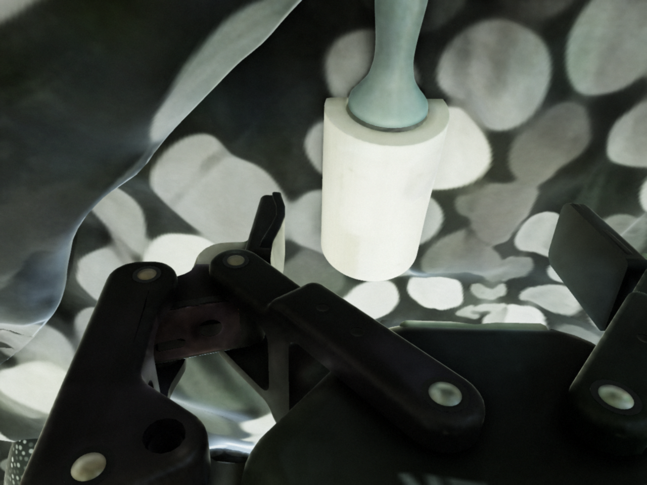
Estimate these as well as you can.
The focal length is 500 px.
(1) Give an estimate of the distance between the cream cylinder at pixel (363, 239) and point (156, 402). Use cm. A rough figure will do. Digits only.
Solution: 21
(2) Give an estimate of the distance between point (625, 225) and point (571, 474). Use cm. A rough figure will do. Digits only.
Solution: 28
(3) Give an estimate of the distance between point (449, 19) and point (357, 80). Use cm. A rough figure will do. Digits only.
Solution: 5
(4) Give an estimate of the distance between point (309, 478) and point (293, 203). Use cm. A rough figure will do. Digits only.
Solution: 24
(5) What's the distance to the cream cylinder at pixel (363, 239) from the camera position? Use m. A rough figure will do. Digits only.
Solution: 0.27
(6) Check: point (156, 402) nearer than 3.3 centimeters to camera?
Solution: no
